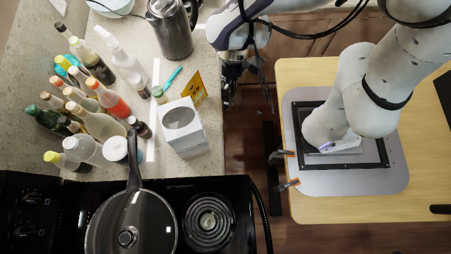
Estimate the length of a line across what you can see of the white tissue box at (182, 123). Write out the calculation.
True size ~ 10.4 cm
Edge pixels: (163, 130), (199, 118)
Apparent size = sqrt((199 - 163)**2 + (130 - 118)**2) = 38 px
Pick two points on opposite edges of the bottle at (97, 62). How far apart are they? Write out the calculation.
True size ~ 6.8 cm
Edge pixels: (89, 71), (102, 58)
Apparent size = sqrt((102 - 89)**2 + (71 - 58)**2) = 18 px
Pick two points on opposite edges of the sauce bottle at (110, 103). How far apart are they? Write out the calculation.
True size ~ 6.5 cm
Edge pixels: (105, 108), (119, 95)
Apparent size = sqrt((119 - 105)**2 + (108 - 95)**2) = 19 px
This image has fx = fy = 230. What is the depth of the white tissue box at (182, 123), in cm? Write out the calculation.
Distance from the camera = focal length * true size / apparent size = 230 * 10.4 / 38 = 62.9 cm
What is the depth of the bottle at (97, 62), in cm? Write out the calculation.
Distance from the camera = focal length * true size / apparent size = 230 * 6.8 / 18 = 86.9 cm
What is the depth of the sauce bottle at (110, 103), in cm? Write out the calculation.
Distance from the camera = focal length * true size / apparent size = 230 * 6.5 / 19 = 78.7 cm
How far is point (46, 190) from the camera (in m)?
0.622
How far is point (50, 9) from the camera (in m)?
0.862
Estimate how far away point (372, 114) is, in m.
0.528
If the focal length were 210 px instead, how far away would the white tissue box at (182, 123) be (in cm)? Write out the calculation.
Distance from the camera = focal length * true size / apparent size = 210 * 10.4 / 38 = 57.5 cm
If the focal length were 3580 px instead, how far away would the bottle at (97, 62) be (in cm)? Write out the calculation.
Distance from the camera = focal length * true size / apparent size = 3580 * 6.8 / 18 = 1352.4 cm
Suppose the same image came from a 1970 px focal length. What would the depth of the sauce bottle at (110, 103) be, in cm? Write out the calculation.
Distance from the camera = focal length * true size / apparent size = 1970 * 6.5 / 19 = 673.9 cm
